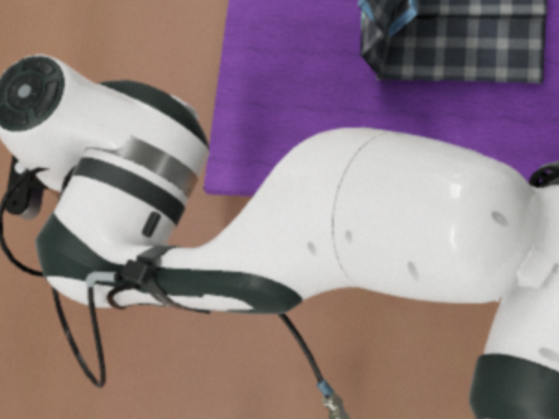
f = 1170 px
Which is closer to where the photo was taken from, the surface at <48, 29> or the surface at <441, 132>? Tell me briefly.
Answer: The surface at <441, 132>, by the look of it.
Work out how far the surface at <151, 111> is from the camera's viewpoint. Tell me briefly.
Answer: Somewhere near 95 centimeters.
which one closer to camera, the surface at <505, 66> or the surface at <320, 268>? Tell me briefly.
Answer: Pretty sure it's the surface at <320, 268>.
Camera distance of the surface at <215, 120>? Tell me briefly.
Answer: Its depth is about 153 centimeters.
Estimate the camera's range to the surface at <224, 223>. Tell me briefly.
Answer: 157 centimeters or so.
Could you work out the distance between the surface at <320, 268> and the surface at <505, 66>? Tell me briefly.
Answer: It comes to 75 centimeters.
